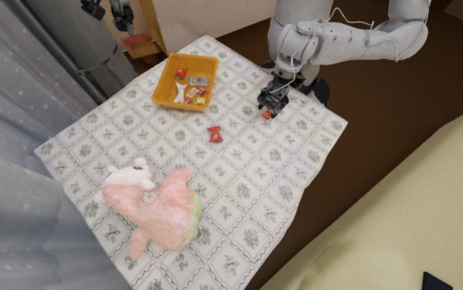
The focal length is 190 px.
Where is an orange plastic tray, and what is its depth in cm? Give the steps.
Pixel: (183, 61)
Opposite edges: (161, 75), (212, 87)
Size in the image = sqrt((212 - 161)^2 + (87 - 75)^2) = 52 px
Real size: about 21.3 cm
Depth = focal length * real size / size in the image = 190 * 21.3 / 52 = 77.8 cm
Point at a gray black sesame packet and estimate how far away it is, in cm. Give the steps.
Pixel: (204, 81)
Opposite edges: (188, 81), (208, 81)
Size in the image = 208 - 188 = 20 px
Real size: about 8.5 cm
Depth = focal length * real size / size in the image = 190 * 8.5 / 20 = 80.8 cm
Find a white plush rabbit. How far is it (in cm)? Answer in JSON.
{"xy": [122, 177], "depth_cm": 48.1}
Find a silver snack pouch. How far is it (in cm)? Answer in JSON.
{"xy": [181, 99], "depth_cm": 77.2}
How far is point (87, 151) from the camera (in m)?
0.67
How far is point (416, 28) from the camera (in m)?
0.53
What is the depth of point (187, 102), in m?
0.76
